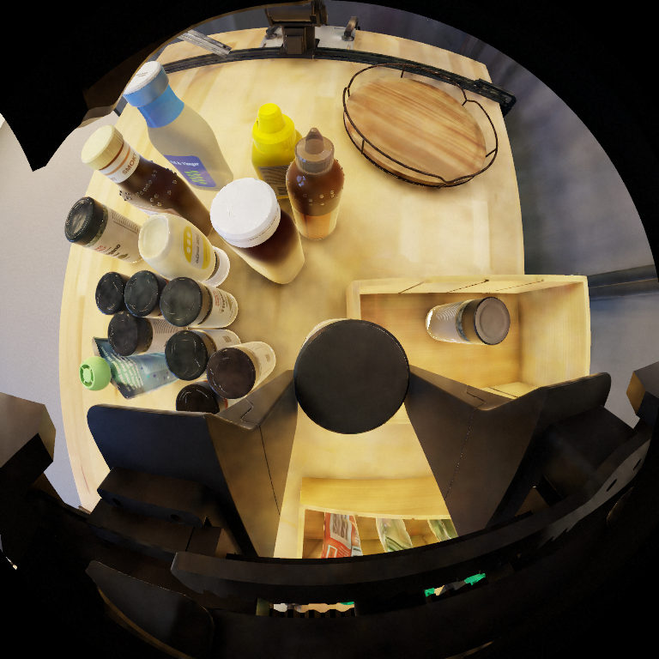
Assess if the brown condiment bottle at (311, 219) is at a larger distance from the camera than the round wooden tray at (443, 140).
Nope
The point at (257, 393) — depth (centimetres)?
About 7.9 cm
In this picture, how far from the camera is the point at (324, 413) (centimetres)?
About 9.6 cm
Which one is deeper in the image, the point at (554, 354) or the point at (322, 332)?
The point at (554, 354)
Range to the point at (524, 373) (centimetres)?
About 31.9 cm
